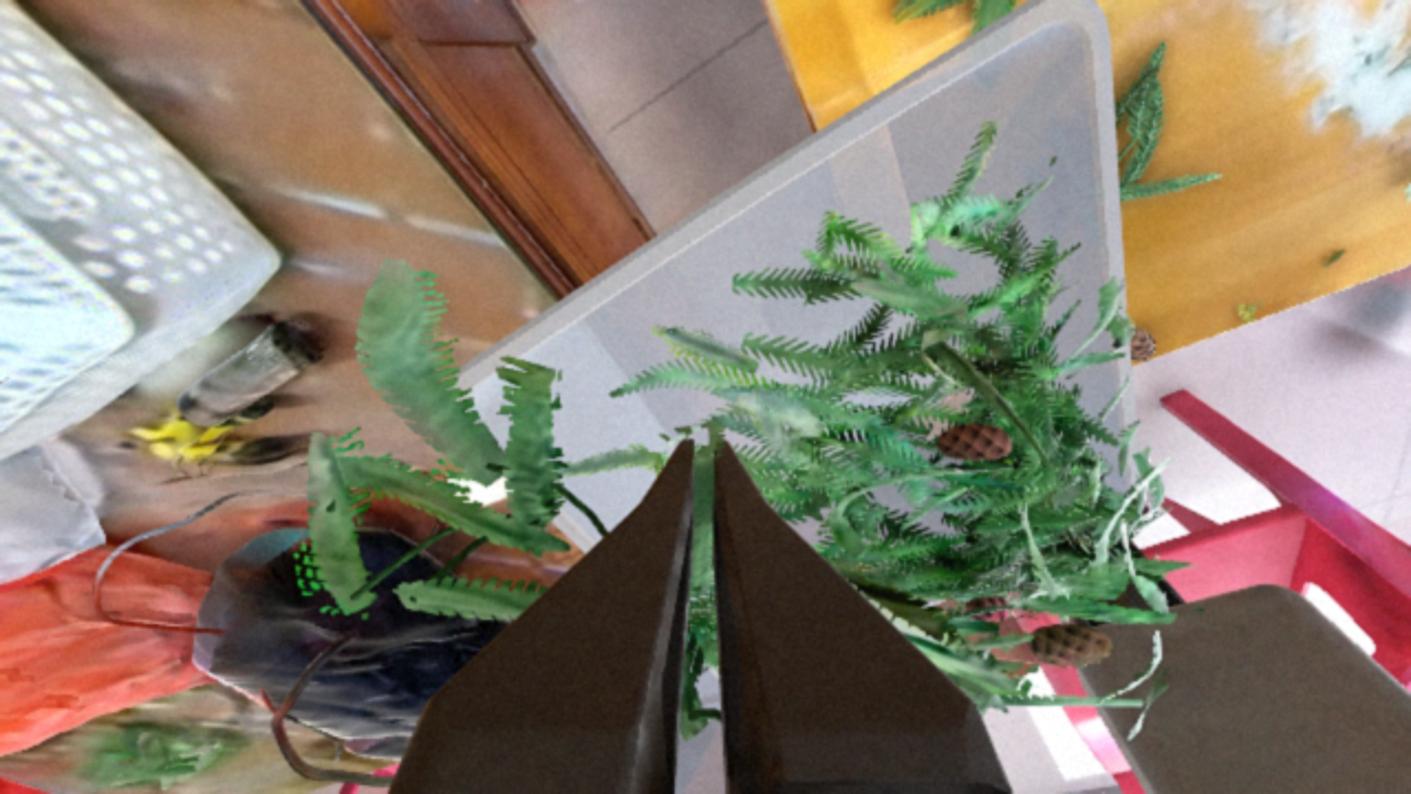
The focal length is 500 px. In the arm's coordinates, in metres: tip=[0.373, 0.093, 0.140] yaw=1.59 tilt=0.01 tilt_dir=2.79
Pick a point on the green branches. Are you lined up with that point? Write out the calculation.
Green branches: pixel (1076, 512)
Where the gripper would land: (704, 211)
Gap right in the picture ≈ 0.137 m
Gap up in the picture ≈ -0.058 m
Picture right, in the arm's axes = (cos(yaw), sin(yaw)) = (cos(1.59), sin(1.59)) = (-0.019, 1.000)
Picture up, in the arm's axes = (-sin(yaw), cos(yaw)) = (-1.000, -0.019)
Move = gap right · picture right + gap up · picture up = 0.137 · (-0.019, 1.000) + (-0.058) · (-1.000, -0.019) = (0.055, 0.138) m
Goal = tip + move = (0.373, 0.093) + (0.055, 0.138) = (0.428, 0.231) m
Distance to move = √(0.055² + 0.138²) = 0.149 m
Lined up (within 0.02 m)? 0.149 ≥ 0.02, so no
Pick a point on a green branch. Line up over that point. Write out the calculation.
Green branch: pixel (1145, 91)
Where the gripper would land: (704, 211)
Gap right in the picture ≈ 0.259 m
Gap up in the picture ≈ 0.064 m
Picture right, in the arm's axes = (cos(yaw), sin(yaw)) = (cos(1.59), sin(1.59)) = (-0.019, 1.000)
Picture up, in the arm's axes = (-sin(yaw), cos(yaw)) = (-1.000, -0.019)
Move = gap right · picture right + gap up · picture up = 0.259 · (-0.019, 1.000) + 0.064 · (-1.000, -0.019) = (-0.069, 0.258) m
Goal = tip + move = (0.373, 0.093) + (-0.069, 0.258) = (0.304, 0.351) m
Distance to move = √((-0.069)² + 0.258²) = 0.267 m
Already lined up (within 0.02 m)? 0.267 ≥ 0.02, so no
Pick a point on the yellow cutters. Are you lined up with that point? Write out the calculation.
Yellow cutters: pixel (265, 406)
Where the gripper would land: (704, 211)
Gap right in the picture ≈ -0.336 m
Gap up in the picture ≈ -0.151 m
Picture right, in the arm's axes = (cos(yaw), sin(yaw)) = (cos(1.59), sin(1.59)) = (-0.019, 1.000)
Picture up, in the arm's axes = (-sin(yaw), cos(yaw)) = (-1.000, -0.019)
Move = gap right · picture right + gap up · picture up = -0.336 · (-0.019, 1.000) + (-0.151) · (-1.000, -0.019) = (0.157, -0.333) m
Goal = tip + move = (0.373, 0.093) + (0.157, -0.333) = (0.530, -0.240) m
Distance to move = √(0.157² + (-0.333)²) = 0.368 m
Lined up (within 0.02 m)? 0.368 ≥ 0.02, so no
